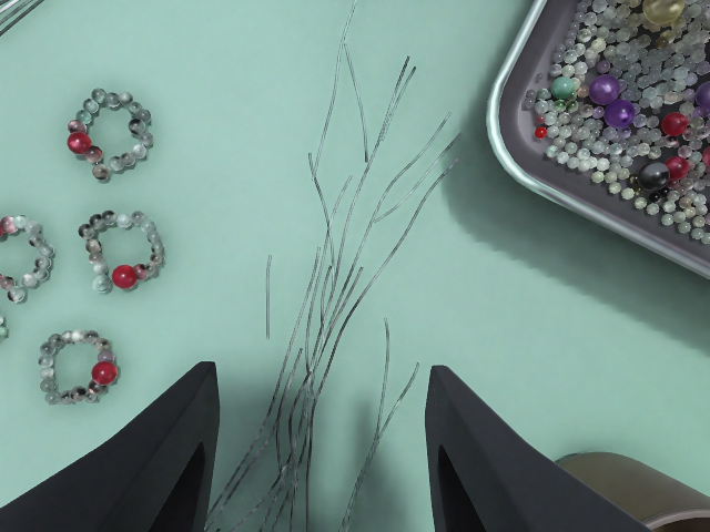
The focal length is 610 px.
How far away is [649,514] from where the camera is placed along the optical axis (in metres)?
0.150

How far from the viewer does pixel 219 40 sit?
20.5 cm

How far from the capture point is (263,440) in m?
0.209

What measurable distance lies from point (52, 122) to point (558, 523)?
200 mm

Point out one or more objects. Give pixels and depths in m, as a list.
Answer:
- beaded ring (77,140): 0.196 m

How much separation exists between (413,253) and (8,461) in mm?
154

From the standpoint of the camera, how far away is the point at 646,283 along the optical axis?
0.695 ft

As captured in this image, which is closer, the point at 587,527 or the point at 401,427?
the point at 587,527

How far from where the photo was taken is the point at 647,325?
0.212 metres

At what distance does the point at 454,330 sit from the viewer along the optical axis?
21.0cm

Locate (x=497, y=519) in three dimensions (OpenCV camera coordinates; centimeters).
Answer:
(1.7, 3.1, 7.5)

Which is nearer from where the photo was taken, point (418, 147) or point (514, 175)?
point (514, 175)

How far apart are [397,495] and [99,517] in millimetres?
162

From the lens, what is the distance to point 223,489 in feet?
0.685

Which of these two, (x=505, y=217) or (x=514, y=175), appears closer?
(x=514, y=175)

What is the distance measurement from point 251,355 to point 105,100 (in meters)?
0.097

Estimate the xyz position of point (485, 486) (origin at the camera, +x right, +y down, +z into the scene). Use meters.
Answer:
(0.017, 0.028, 0.079)

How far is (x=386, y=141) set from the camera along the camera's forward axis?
0.208 m
